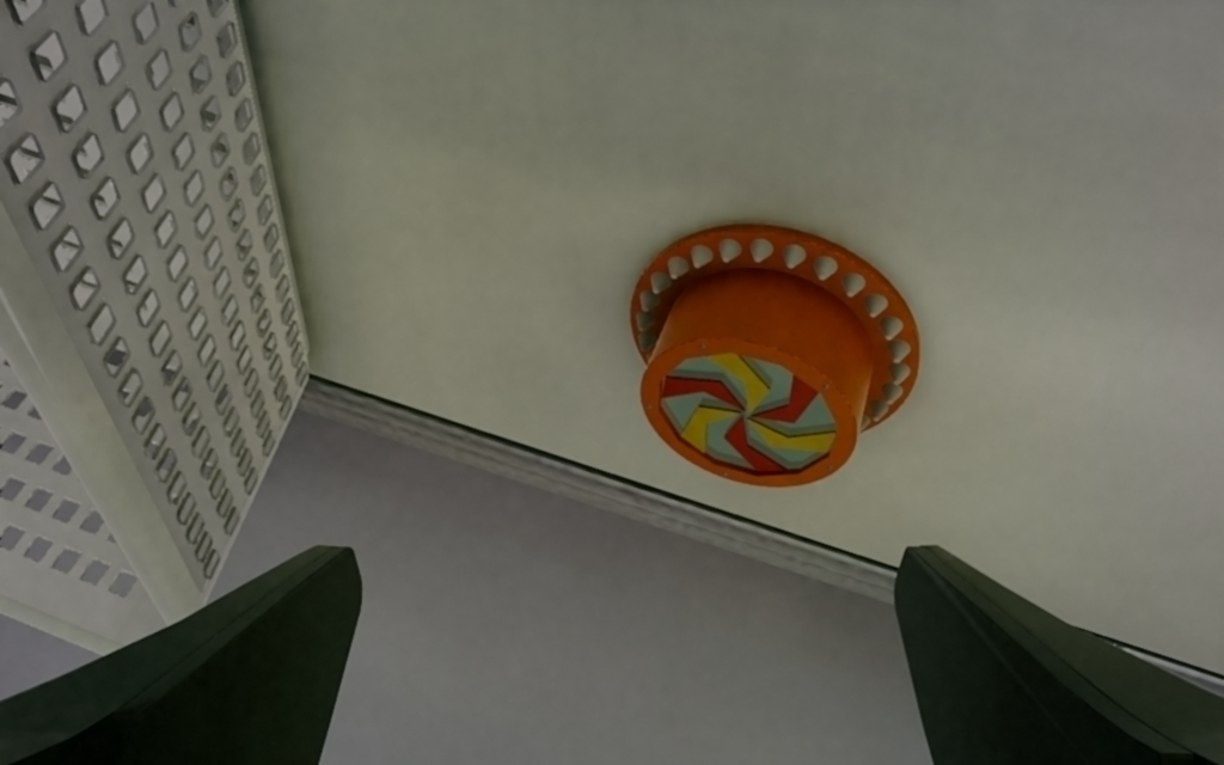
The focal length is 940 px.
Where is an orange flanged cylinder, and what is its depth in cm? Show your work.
Location: (752, 318)
Opposite edges: (662, 250), (856, 440)
Span in pixels = √((856 − 662)² + (440 − 250)²) = 272 px
True span ≈ 7.0 cm
Depth = focal length × true span / span in pixels = 940 × 7.0 / 272 = 24.2 cm
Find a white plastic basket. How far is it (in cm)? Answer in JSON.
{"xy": [171, 336], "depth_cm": 22.4}
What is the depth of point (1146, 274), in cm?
20.7
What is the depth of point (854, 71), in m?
0.195
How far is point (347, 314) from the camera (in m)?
0.319
